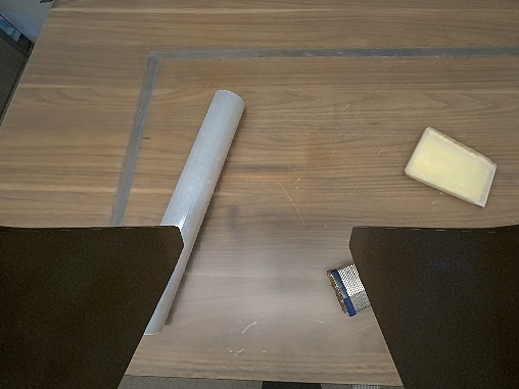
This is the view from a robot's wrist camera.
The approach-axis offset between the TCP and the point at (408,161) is 23.1 centimetres.
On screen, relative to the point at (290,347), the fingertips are higher.
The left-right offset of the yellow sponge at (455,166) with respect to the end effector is 24.9 centimetres to the right.
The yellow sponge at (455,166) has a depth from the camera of 33.4 centimetres.
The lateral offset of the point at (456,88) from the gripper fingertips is 29.0 centimetres to the right.
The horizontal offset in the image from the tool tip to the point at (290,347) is 2.2 centimetres to the right.
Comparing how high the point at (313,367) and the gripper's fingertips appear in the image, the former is lower.
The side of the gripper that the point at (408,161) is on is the right.
